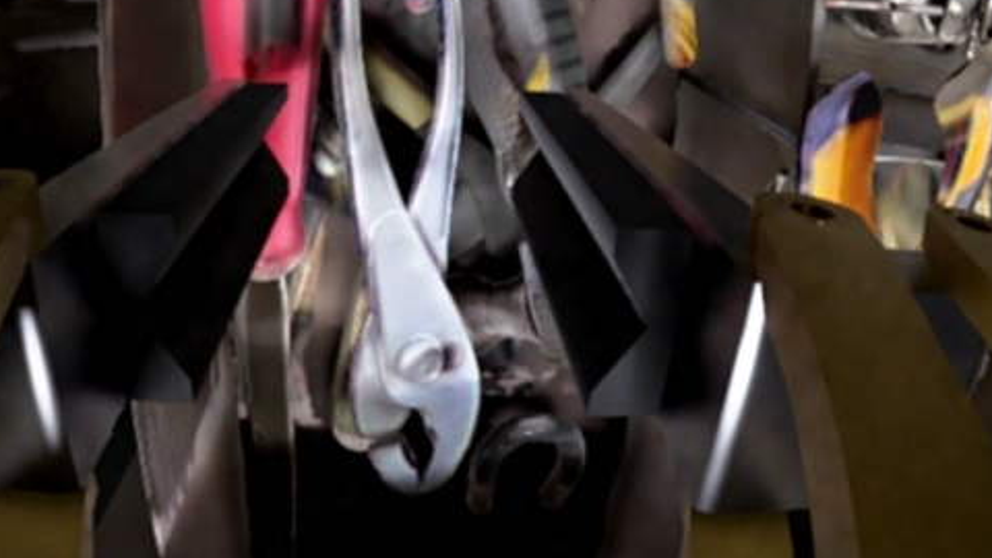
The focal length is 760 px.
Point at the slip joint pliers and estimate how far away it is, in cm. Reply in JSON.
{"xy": [426, 373], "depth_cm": 20.3}
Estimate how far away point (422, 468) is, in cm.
26.3
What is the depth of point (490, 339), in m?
0.212
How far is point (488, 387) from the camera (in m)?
0.237
